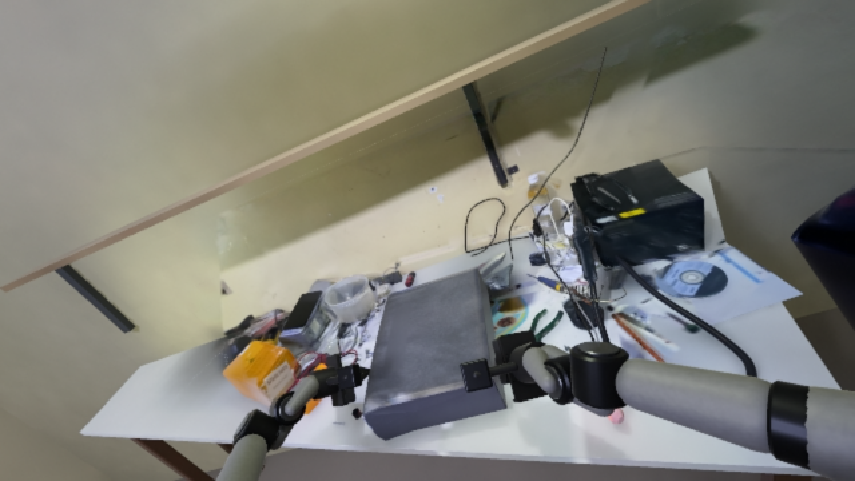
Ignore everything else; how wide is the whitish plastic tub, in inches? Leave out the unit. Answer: 5.3
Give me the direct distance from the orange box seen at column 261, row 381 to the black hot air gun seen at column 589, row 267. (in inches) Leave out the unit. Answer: 32.7
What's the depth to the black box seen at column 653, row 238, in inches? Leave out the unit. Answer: 31.2
